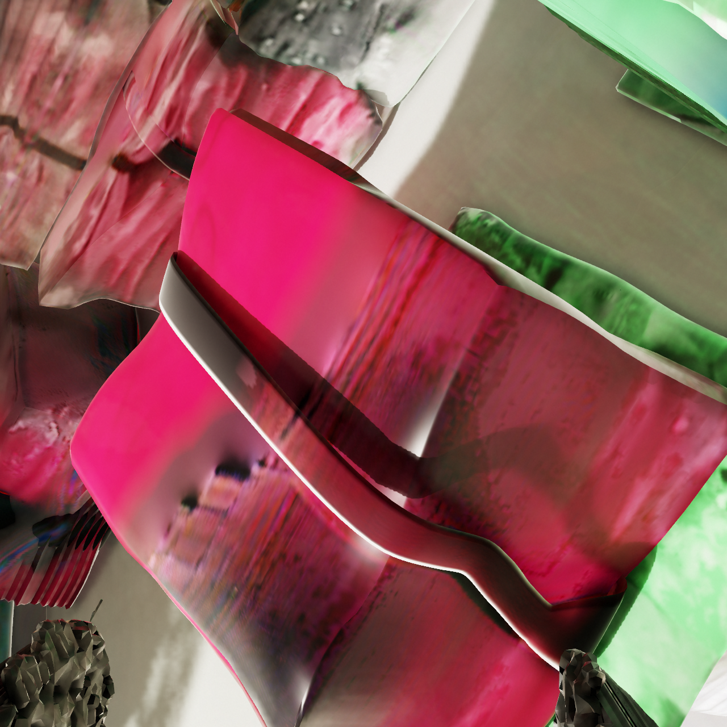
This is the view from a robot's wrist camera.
end effector advance needed to reach the surface at 175,515: 18.6 centimetres
shift to point the fingers at the surface at 675,25: right by 7.6 centimetres, up by 6.0 centimetres
side offset from the jaws to the surface at 175,515: left by 7.7 centimetres
the surface at 328,581 along-axis distance ahead of gripper: 12.7 centimetres
